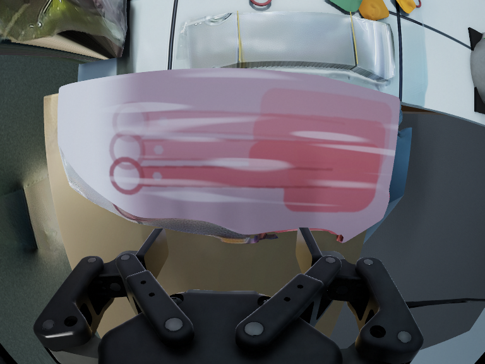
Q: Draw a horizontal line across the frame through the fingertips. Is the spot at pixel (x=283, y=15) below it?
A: no
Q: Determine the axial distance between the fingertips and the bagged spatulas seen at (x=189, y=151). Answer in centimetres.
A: 1.7 cm
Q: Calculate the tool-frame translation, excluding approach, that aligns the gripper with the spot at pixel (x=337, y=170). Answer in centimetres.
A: right: 7.8 cm, up: 4.3 cm
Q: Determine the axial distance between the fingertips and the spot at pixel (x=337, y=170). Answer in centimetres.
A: 1.4 cm
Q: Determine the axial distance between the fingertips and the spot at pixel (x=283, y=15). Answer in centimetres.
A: 14.9 cm
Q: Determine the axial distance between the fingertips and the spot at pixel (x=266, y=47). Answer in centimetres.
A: 15.0 cm
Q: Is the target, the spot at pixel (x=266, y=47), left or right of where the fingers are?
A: right
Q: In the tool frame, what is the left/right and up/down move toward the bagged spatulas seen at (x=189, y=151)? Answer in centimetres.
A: left: 3.1 cm, up: 5.5 cm
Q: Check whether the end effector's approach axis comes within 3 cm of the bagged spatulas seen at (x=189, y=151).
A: no
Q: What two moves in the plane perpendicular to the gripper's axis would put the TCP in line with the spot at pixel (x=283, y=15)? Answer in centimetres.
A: right: 5.9 cm, up: 22.1 cm
